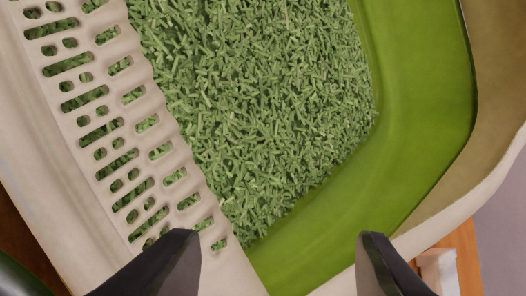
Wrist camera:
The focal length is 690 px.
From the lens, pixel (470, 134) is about 50 centimetres away.
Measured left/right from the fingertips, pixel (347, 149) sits 2 centimetres right.
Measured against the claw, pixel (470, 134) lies right.
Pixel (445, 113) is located 40 centimetres from the end effector's fingertips.
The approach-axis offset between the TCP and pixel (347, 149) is 25 centimetres.
